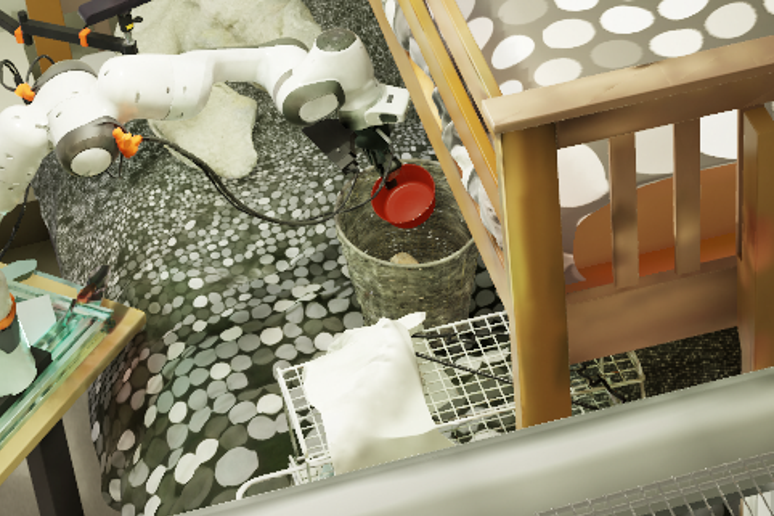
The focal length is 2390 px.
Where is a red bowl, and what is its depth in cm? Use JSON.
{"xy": [416, 190], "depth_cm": 429.9}
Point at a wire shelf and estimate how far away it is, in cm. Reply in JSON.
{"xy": [283, 388], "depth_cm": 386.8}
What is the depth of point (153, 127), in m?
4.953
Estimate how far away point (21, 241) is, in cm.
588.7
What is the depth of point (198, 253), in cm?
470.9
